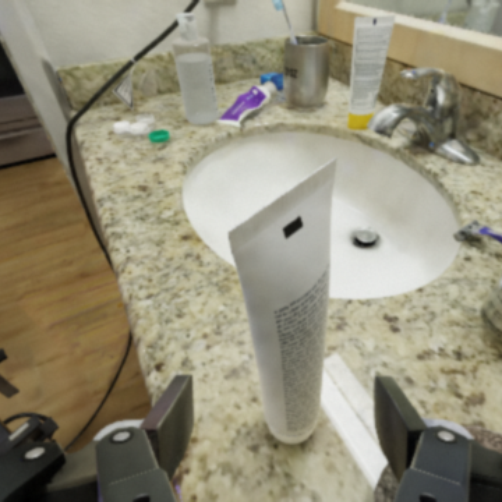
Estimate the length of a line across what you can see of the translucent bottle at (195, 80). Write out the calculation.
Actual size ≈ 5.5 cm
Edge pixels: (179, 83), (213, 77)
Size in the image = √((213 - 179)² + (83 - 77)²) = 35 px
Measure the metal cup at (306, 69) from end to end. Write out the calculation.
Actual size ≈ 13.2 cm
Edge pixels: (306, 35), (306, 108)
Size in the image = 108 - 35 = 73 px
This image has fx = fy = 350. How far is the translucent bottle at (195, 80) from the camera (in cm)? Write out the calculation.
Depth = focal length · actual size / size in the image = 350 · 5.5 / 35 = 55.0 cm
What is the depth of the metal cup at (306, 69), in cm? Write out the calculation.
Depth = focal length · actual size / size in the image = 350 · 13.2 / 73 = 63.3 cm
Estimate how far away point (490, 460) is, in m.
0.089
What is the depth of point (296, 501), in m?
0.216
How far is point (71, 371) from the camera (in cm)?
118.0
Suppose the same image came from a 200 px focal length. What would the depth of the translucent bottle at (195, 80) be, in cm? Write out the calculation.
Depth = focal length · actual size / size in the image = 200 · 5.5 / 35 = 31.4 cm
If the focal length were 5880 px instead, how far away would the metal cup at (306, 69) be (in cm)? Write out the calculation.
Depth = focal length · actual size / size in the image = 5880 · 13.2 / 73 = 1063.2 cm
